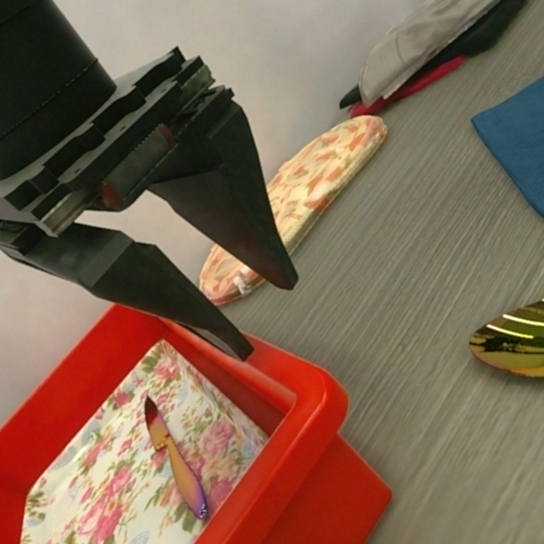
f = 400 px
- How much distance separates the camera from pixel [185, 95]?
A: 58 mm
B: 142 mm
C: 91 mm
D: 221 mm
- B
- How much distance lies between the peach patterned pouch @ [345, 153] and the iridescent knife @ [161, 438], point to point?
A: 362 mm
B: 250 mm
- A
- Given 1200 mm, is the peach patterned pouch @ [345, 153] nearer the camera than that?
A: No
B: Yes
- B
